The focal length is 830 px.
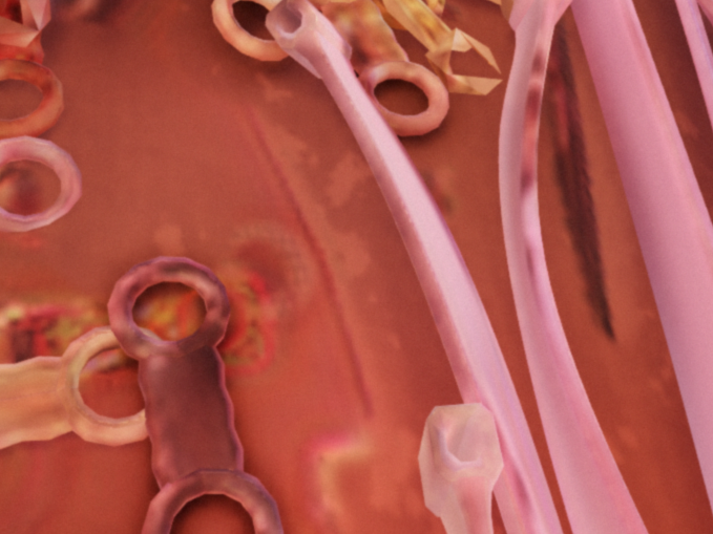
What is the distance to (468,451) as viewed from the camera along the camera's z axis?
0.131 m

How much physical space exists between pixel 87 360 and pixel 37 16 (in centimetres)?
7.6

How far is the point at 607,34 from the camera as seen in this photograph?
0.179 m

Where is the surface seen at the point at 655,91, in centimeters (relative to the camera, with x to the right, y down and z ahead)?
(5.6, -3.3, 15.7)

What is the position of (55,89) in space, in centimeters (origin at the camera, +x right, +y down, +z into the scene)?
(-6.1, -3.6, 16.1)

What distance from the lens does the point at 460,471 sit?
0.392 ft

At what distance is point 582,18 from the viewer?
193mm

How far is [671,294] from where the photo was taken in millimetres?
145

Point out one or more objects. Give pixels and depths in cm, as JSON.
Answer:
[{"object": "dark double-ring connector", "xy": [196, 457], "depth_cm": 12.8}]

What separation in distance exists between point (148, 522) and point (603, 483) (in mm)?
67

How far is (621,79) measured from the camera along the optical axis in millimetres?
170

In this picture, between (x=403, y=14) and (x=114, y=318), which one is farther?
(x=403, y=14)

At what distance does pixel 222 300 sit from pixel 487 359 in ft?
0.152

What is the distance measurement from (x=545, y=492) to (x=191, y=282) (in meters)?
0.068

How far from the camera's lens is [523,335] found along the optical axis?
154 mm

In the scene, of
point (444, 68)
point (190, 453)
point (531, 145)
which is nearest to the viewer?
point (190, 453)

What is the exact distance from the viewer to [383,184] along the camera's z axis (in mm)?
149

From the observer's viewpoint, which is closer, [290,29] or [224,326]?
[224,326]
